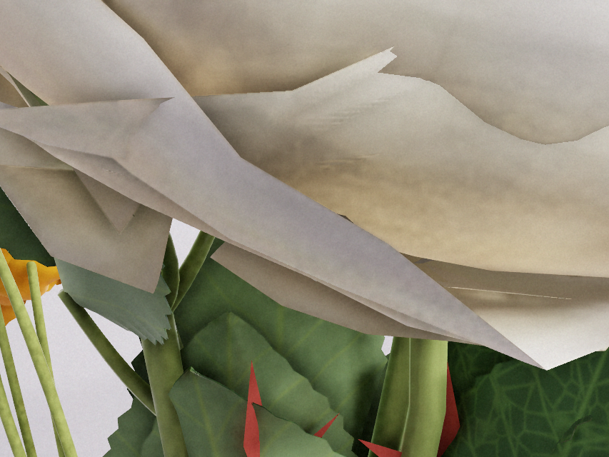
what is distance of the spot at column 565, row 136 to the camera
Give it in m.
around 0.032 m
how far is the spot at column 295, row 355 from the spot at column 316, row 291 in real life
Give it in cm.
around 4.5 cm
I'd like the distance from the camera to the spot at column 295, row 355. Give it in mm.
around 94 mm
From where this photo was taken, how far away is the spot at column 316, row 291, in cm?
around 5.1 cm
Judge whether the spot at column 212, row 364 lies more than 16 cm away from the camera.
no
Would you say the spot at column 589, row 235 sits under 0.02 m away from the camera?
no
